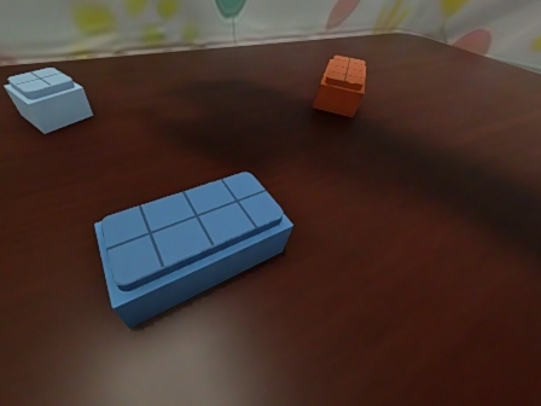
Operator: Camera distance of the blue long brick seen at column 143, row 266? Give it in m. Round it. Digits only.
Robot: 0.07
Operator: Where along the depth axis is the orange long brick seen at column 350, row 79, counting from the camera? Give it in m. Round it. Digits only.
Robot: 0.19
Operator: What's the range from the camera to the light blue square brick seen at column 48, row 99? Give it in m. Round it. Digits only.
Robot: 0.12
